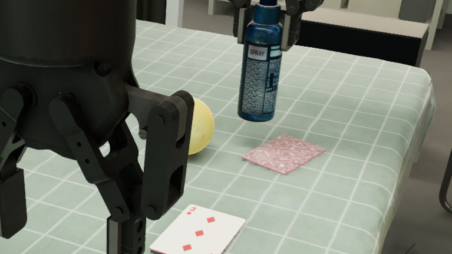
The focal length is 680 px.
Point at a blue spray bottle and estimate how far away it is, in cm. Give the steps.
Pixel: (254, 101)
Edges: (255, 121), (267, 5)
Apparent size = √((267 − 255)² + (121 − 5)²) = 117 px
Physical size ≈ 12.1 cm
Distance from the camera = focal length × physical size ÷ apparent size = 680 × 12.1 ÷ 117 = 70.3 cm
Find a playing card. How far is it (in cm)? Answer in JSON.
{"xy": [205, 243], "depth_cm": 58.4}
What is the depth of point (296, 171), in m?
0.708
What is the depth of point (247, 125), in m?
0.812
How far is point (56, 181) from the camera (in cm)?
68.0
